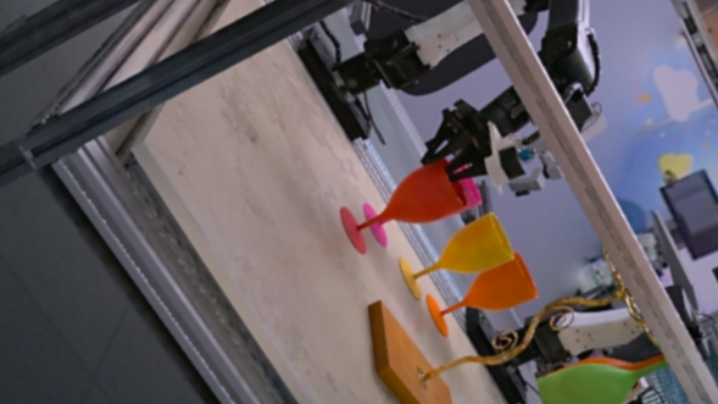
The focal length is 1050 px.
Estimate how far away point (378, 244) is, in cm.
160.6
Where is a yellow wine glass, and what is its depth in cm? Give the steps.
Position in the image: (480, 244)
Edge pixels: (406, 283), (504, 234)
Apparent size = sqrt((504 - 406)**2 + (283 - 234)**2) = 110 px
Actual size ~ 18.1 cm
Depth = focal length * actual size / apparent size = 1050 * 18.1 / 110 = 172.8 cm
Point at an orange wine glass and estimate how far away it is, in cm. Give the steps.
Position in the image: (506, 277)
Edge pixels: (434, 319), (529, 273)
Apparent size = sqrt((529 - 434)**2 + (319 - 273)**2) = 106 px
Actual size ~ 17.9 cm
Depth = focal length * actual size / apparent size = 1050 * 17.9 / 106 = 177.3 cm
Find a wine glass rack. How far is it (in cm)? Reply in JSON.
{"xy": [433, 402], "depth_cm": 140.9}
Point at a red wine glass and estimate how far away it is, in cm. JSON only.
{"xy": [413, 205], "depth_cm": 145.9}
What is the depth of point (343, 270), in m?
1.384
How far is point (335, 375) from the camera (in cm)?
118.3
